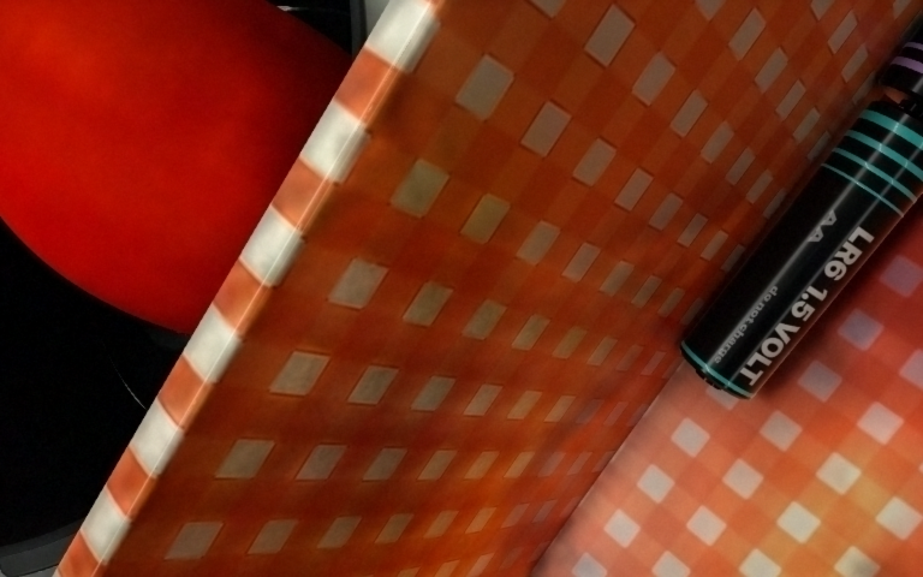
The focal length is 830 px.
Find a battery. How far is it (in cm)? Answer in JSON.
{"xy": [746, 346], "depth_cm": 12.9}
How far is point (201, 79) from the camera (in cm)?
10.7
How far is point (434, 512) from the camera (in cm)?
11.3
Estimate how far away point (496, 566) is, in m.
0.142
